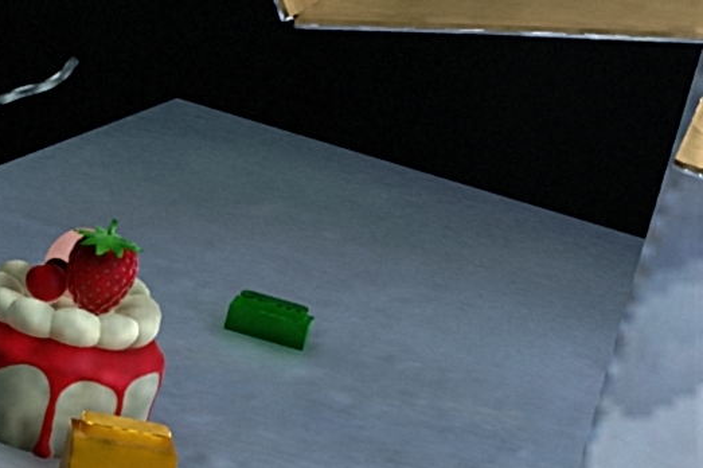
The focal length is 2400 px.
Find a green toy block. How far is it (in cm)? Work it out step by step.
Pixel: (261, 320)
Endpoints: (228, 307), (311, 330)
Span in pixels = √((311 − 228)² + (330 − 307)²) = 86 px
True span ≈ 3.3 cm
Depth = focal length × true span ÷ span in pixels = 2400 × 3.3 ÷ 86 = 92.1 cm
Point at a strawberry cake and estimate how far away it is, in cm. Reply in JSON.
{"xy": [93, 355], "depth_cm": 73.3}
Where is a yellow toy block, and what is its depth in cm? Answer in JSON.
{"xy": [128, 460], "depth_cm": 70.3}
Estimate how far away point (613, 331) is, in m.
1.06
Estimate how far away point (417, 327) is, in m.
0.98
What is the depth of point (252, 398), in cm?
84.1
